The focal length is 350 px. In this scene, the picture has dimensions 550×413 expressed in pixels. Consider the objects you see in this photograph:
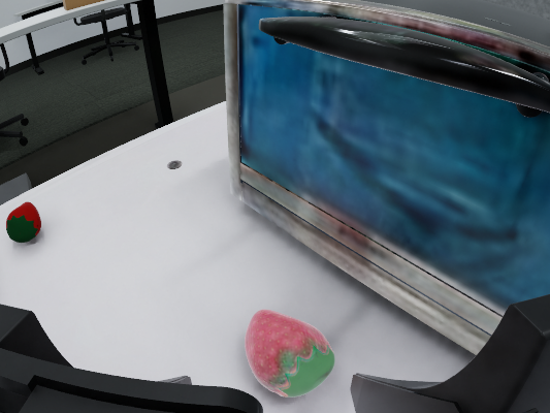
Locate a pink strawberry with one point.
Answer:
(302,366)

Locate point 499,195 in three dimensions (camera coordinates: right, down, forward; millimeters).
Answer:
(114, -3, 150)

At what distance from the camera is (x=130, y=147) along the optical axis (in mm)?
454

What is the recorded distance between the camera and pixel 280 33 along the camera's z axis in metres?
0.141

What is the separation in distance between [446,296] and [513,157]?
10.2 cm

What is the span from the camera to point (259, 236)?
1.047 ft

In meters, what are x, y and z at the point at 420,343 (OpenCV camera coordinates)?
(0.107, 0.103, 0.228)

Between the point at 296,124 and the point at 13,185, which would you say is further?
the point at 13,185

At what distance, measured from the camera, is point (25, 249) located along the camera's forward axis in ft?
0.991

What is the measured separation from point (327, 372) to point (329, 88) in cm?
17.1

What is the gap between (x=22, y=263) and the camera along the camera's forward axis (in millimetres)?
287

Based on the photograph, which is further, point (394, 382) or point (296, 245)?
point (296, 245)

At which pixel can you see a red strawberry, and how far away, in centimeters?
[21,224], 28.9 centimeters

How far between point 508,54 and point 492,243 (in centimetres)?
9.9

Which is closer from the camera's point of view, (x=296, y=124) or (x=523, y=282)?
(x=523, y=282)

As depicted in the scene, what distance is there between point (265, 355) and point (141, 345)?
0.347ft

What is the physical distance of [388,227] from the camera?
21.5cm

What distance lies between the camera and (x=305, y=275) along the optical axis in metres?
0.284

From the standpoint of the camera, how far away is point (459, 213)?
0.172m
